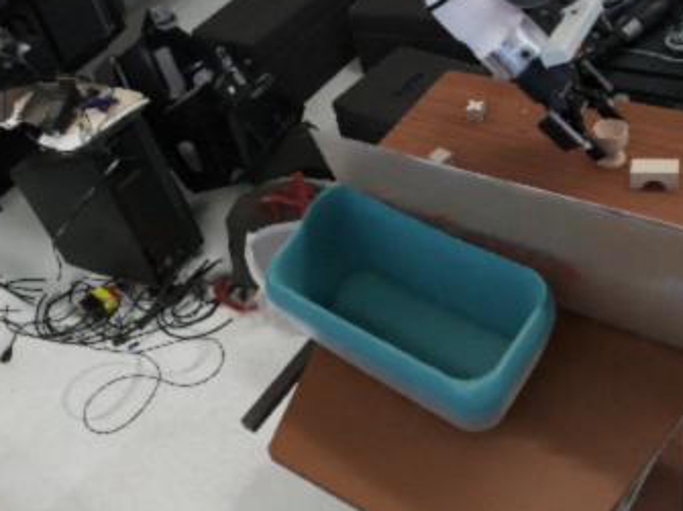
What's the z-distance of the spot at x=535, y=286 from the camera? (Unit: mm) 1159 millimetres
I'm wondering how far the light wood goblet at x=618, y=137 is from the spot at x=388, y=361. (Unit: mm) 468 millimetres
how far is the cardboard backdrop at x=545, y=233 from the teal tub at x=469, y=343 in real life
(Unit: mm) 236 millimetres
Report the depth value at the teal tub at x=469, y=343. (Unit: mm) 1308 millimetres
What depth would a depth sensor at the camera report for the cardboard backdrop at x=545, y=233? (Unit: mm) 1148 millimetres
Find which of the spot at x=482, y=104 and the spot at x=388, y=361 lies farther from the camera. the spot at x=482, y=104
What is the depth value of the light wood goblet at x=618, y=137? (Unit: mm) 1262 millimetres
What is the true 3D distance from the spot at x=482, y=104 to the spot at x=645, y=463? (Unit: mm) 611 millimetres
